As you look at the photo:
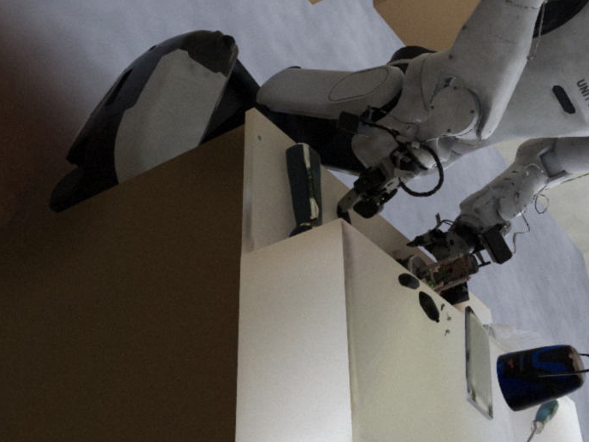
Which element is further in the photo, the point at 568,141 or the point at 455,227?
the point at 568,141

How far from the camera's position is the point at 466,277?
140.8 centimetres

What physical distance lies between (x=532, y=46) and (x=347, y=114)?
1.249 feet

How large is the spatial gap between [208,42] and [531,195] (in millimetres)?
910

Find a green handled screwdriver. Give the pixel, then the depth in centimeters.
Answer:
(551, 408), 141.6 centimeters

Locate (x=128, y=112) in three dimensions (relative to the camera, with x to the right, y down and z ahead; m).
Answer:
(-0.373, -0.245, 1.840)

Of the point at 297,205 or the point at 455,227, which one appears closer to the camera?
the point at 297,205

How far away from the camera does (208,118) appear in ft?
6.34

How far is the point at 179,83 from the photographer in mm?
1919

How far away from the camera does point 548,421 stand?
1388mm

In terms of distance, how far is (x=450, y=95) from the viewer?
1209 mm

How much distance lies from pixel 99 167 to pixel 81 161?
0.640 feet

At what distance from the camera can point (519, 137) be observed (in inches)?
62.76

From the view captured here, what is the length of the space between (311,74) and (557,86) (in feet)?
2.18

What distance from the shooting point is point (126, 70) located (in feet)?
6.72

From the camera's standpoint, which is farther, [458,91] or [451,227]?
[451,227]

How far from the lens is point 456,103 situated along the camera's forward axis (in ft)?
3.95

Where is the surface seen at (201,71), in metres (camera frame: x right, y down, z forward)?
(-0.229, -0.368, 2.000)

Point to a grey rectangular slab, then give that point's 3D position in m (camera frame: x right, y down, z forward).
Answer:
(476,375), at (0.277, 0.236, 1.217)
